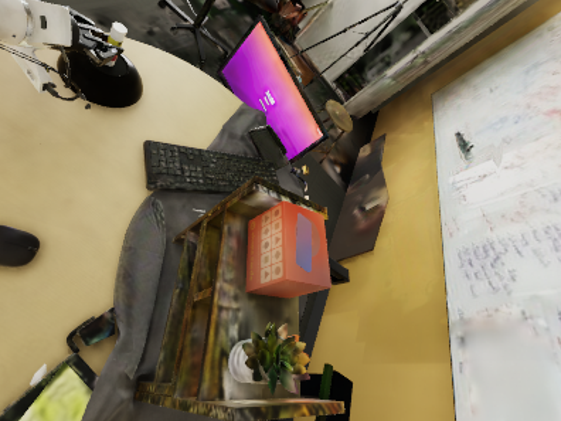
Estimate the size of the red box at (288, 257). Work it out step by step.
Real size ~ 16.0 cm
Edges: (287, 297), (291, 204)
Size in the image = sqrt((291 - 287)**2 + (297 - 204)**2) = 93 px
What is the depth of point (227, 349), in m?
0.406
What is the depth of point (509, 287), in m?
1.067
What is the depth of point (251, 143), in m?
1.013
